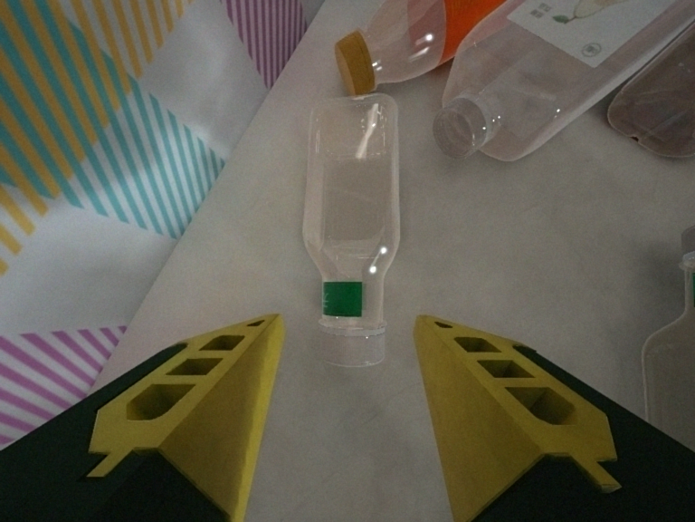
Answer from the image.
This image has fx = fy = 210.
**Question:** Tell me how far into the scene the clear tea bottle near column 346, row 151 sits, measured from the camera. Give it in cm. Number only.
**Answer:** 12.2

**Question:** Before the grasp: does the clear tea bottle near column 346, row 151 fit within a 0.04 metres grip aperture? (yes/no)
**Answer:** no

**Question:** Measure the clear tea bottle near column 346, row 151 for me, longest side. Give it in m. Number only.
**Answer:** 0.141

